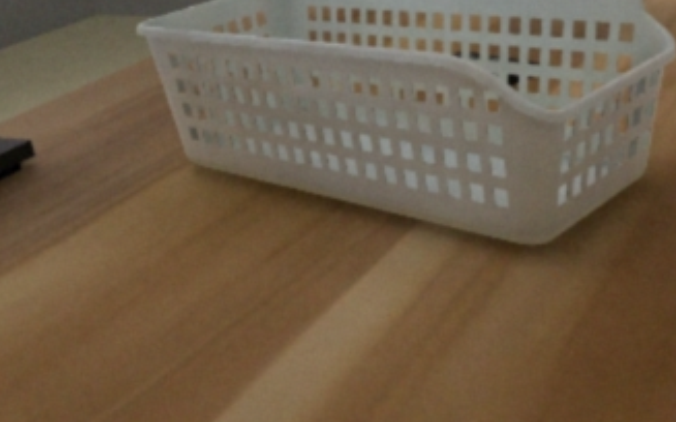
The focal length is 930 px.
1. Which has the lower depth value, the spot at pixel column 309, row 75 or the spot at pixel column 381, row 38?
the spot at pixel column 309, row 75
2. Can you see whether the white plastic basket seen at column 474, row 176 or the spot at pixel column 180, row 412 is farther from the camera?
the white plastic basket seen at column 474, row 176
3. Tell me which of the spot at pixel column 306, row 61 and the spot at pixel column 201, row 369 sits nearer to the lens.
the spot at pixel column 201, row 369
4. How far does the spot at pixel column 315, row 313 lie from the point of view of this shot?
37.7 centimeters
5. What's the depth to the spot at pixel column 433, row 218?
43.8 centimeters
